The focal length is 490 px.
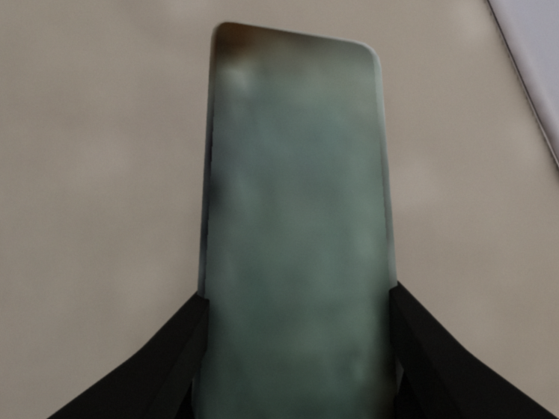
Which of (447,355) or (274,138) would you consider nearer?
(447,355)

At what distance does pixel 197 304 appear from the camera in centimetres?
10.1

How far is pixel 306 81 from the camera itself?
11.2 centimetres

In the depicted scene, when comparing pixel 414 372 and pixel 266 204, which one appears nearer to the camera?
pixel 414 372

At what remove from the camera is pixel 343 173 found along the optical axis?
0.353ft

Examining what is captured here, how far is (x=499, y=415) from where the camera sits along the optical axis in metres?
0.062

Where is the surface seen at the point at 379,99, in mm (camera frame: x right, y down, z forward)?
(22, -25, 111)

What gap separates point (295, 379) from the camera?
0.327ft

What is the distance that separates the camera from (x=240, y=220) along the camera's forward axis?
106 millimetres

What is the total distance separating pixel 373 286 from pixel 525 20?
0.181 m

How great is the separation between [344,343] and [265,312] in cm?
1.7

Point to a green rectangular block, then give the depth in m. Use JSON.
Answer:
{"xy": [263, 182], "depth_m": 0.108}

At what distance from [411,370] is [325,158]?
0.155ft

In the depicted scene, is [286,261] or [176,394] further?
[286,261]

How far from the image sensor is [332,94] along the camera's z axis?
111 mm

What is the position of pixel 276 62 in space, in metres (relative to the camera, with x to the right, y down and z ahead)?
(-0.001, -0.034, 0.113)

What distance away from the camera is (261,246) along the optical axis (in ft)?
0.345
